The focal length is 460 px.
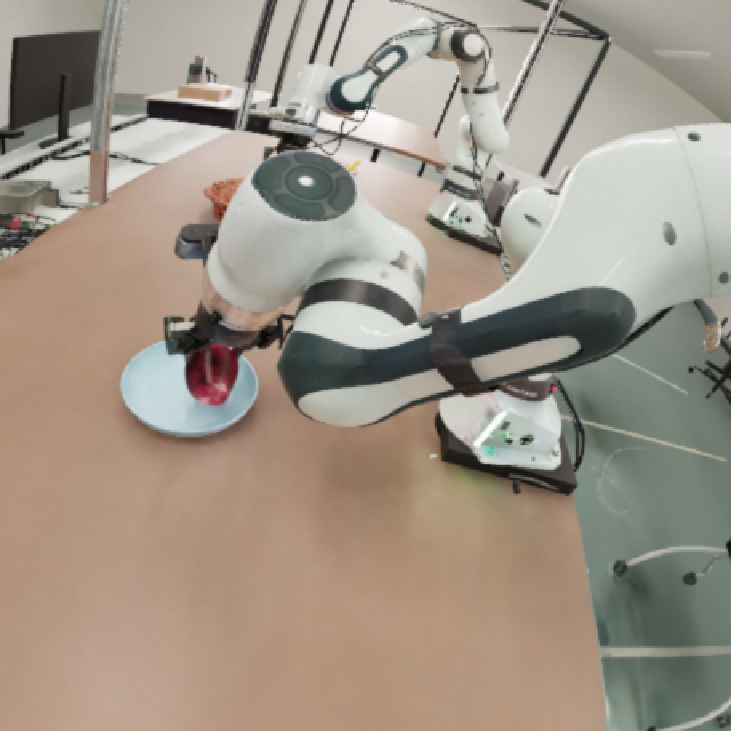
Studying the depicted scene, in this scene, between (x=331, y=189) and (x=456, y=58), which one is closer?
(x=331, y=189)

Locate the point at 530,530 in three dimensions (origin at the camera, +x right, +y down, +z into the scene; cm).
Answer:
(24.7, 23.8, 62.8)

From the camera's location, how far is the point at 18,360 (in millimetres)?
593

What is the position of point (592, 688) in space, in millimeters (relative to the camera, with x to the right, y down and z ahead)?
(299, 402, 442)

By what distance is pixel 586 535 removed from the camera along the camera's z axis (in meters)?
1.673

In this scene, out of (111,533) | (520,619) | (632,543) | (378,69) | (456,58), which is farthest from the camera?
(632,543)

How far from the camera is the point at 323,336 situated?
31.9 cm

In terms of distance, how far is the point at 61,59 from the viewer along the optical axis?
126.7cm

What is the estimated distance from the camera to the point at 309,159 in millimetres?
311

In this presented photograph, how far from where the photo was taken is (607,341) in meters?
0.241

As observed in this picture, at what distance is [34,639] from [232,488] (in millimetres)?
299

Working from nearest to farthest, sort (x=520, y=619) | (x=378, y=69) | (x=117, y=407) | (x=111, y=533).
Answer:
(x=111, y=533) < (x=520, y=619) < (x=117, y=407) < (x=378, y=69)

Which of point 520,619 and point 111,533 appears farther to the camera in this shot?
point 520,619

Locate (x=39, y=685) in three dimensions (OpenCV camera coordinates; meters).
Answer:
(-0.320, 0.286, 0.288)

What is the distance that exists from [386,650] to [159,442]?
0.384 meters

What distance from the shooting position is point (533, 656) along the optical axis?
0.465m

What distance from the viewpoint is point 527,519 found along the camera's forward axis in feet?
2.112

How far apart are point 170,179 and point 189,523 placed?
119.3 centimetres

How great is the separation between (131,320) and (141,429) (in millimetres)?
256

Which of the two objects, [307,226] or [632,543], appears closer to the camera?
[307,226]

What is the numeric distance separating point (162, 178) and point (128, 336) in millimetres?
847

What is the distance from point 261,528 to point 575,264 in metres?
0.440

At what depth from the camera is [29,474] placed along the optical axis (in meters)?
0.461
